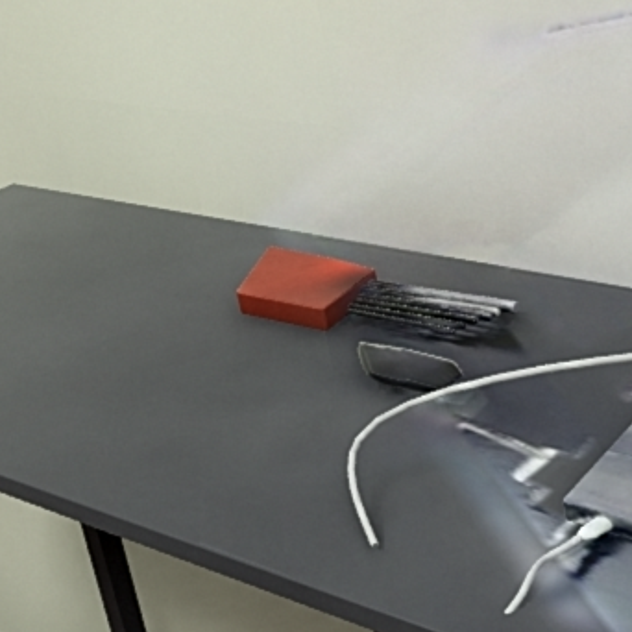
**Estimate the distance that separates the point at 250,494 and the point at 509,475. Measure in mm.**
158 millimeters

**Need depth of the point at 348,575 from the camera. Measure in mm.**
798 millimeters

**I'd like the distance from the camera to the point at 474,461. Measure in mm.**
889 millimeters

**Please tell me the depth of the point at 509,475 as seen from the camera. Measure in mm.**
866 millimeters

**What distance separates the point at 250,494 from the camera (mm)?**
899 millimeters

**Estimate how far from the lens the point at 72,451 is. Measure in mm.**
992 millimeters

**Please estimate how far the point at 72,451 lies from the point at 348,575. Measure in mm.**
269 millimeters

